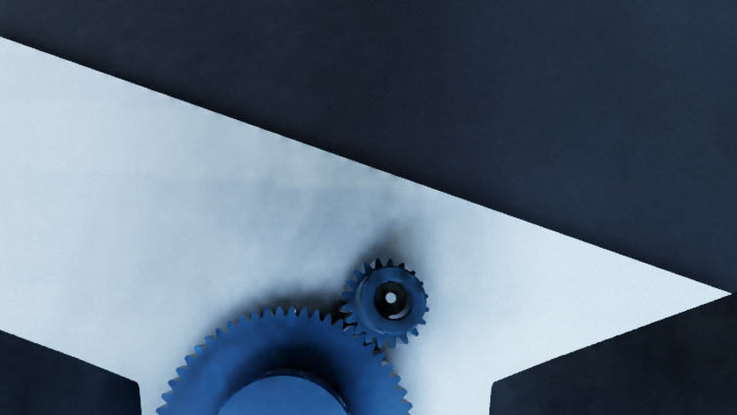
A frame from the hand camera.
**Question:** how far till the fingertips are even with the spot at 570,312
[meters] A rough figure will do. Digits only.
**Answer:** 0.04

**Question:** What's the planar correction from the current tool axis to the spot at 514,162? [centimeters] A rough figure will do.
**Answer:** 7 to the right, 4 up

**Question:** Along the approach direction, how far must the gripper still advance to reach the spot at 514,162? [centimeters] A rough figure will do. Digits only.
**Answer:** 7

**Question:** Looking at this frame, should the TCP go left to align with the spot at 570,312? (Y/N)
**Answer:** N

